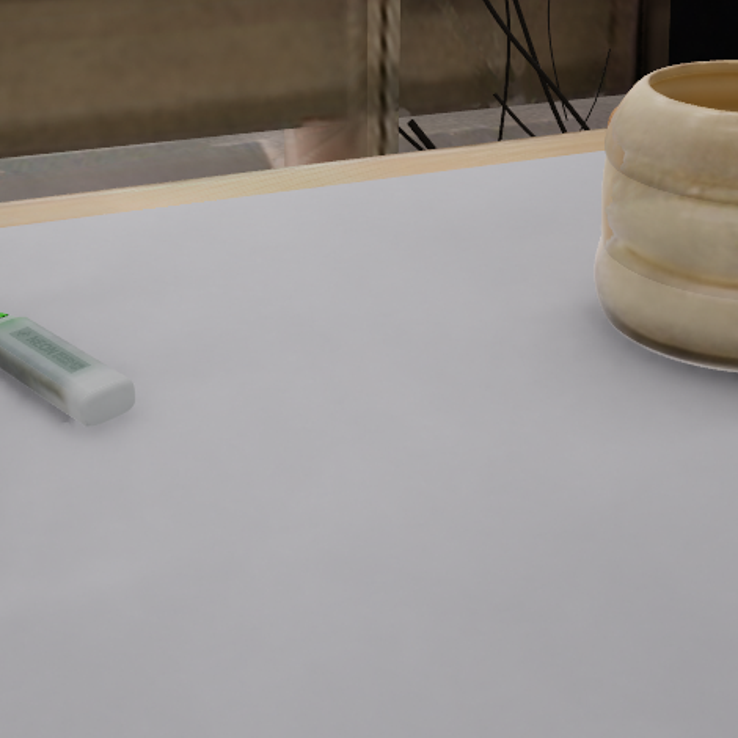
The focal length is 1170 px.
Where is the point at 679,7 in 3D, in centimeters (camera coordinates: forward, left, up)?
(175.2, -46.0, 54.1)

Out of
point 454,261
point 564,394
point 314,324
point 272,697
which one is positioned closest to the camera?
point 272,697

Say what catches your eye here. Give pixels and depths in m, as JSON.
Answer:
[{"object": "highlighter pen", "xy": [0, 332], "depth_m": 0.448}]

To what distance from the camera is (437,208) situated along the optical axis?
611 millimetres

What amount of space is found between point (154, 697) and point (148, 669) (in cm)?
1.0

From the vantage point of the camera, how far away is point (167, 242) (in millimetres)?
568

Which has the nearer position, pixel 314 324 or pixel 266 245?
pixel 314 324

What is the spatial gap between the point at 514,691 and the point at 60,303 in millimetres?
283

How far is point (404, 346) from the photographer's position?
0.473 m

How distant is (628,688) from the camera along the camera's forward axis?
31.1 centimetres

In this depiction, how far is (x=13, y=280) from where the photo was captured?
20.73 inches

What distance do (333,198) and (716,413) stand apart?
0.858 feet

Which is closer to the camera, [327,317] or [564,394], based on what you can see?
[564,394]

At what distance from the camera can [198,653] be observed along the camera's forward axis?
12.42 inches

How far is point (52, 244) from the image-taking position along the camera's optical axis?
56.6 cm

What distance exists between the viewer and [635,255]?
0.457 m

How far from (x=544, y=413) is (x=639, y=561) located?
84 millimetres

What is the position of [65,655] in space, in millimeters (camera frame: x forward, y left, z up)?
(313, 81, -76)
